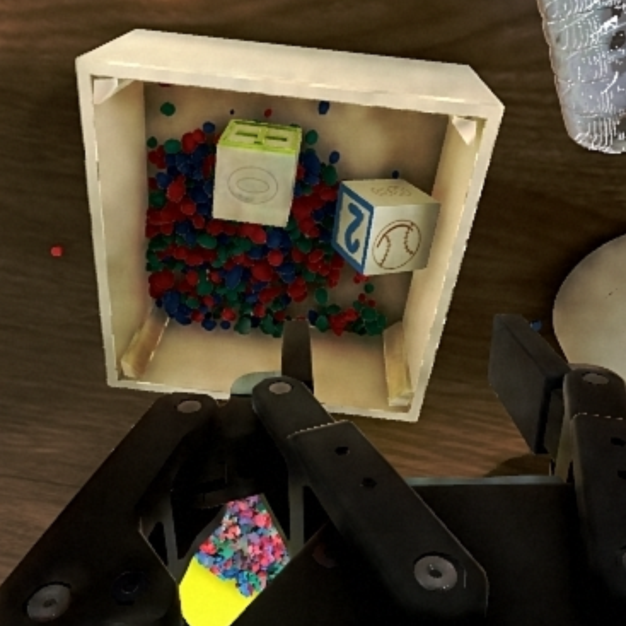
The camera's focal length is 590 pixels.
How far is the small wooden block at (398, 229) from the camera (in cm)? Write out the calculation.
Actual span ≈ 4.1 cm
Edges: (334, 221), (434, 234)
Apparent span = sqrt((434 - 334)^2 + (234 - 221)^2) = 101 px
Depth = focal length * actual span / apparent span = 590 * 4.1 / 101 = 24.0 cm
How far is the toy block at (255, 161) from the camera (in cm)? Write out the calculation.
Actual span ≈ 3.9 cm
Edges: (248, 221), (261, 123)
Apparent span = sqrt((261 - 248)^2 + (221 - 123)^2) = 99 px
Depth = focal length * actual span / apparent span = 590 * 3.9 / 99 = 23.2 cm
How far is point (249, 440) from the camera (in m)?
0.12
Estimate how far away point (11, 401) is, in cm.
34.9
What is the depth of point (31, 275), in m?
0.30
